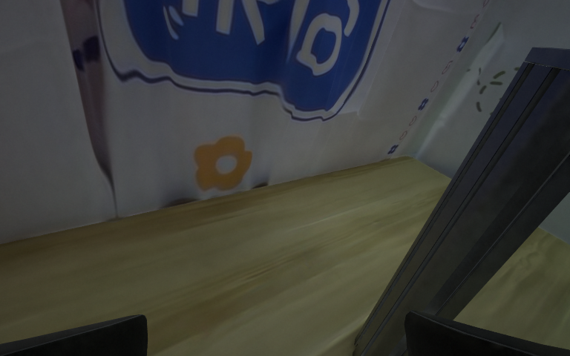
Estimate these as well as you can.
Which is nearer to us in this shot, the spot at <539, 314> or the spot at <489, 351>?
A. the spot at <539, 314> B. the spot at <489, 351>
B
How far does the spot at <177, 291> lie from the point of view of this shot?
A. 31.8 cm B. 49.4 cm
A
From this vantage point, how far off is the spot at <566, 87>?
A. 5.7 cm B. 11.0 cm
B
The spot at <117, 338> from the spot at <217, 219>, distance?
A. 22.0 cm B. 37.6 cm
B
